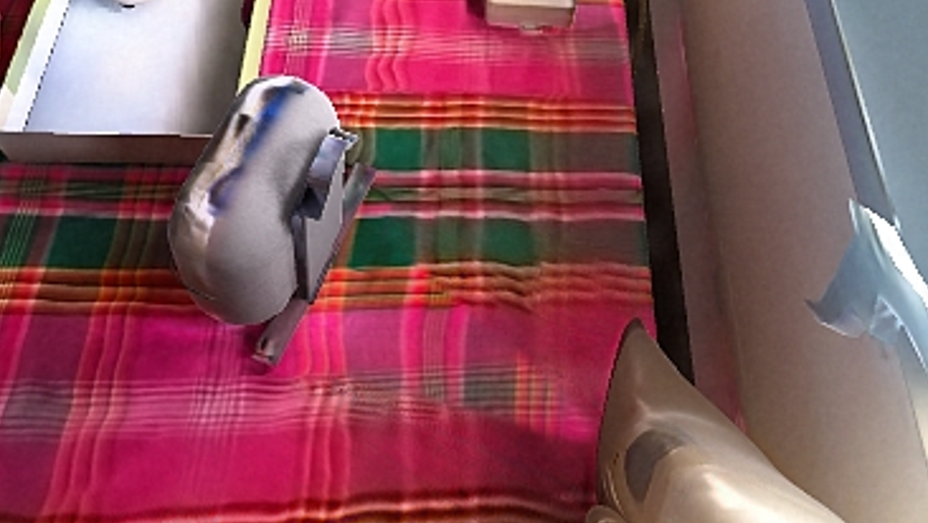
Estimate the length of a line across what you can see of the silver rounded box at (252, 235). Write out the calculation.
Real size ≈ 14.4 cm
Edges: (207, 314), (331, 101)
Size in the image = √((331 − 207)² + (314 − 101)²) = 246 px
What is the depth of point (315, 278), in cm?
50.5
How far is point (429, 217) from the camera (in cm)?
56.3
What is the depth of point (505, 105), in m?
0.62
